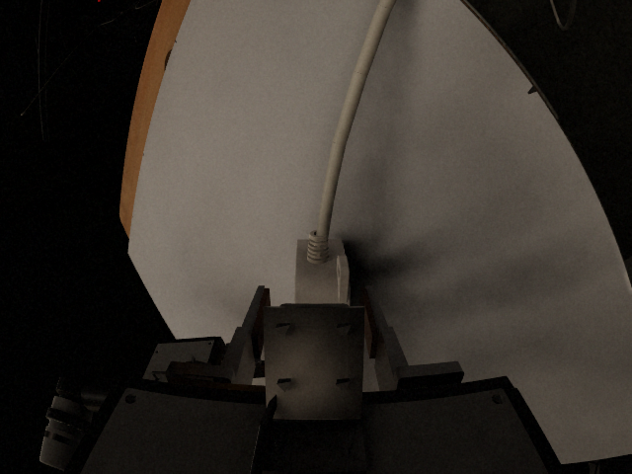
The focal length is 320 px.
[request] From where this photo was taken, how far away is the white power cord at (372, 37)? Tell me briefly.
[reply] About 13 cm.
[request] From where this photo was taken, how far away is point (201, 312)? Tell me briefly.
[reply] About 48 cm.
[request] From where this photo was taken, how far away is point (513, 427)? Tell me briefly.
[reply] About 7 cm.
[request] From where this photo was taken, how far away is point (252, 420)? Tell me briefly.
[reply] About 8 cm.
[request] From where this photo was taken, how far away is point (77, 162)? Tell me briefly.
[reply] About 143 cm.
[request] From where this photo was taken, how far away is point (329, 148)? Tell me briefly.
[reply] About 20 cm.
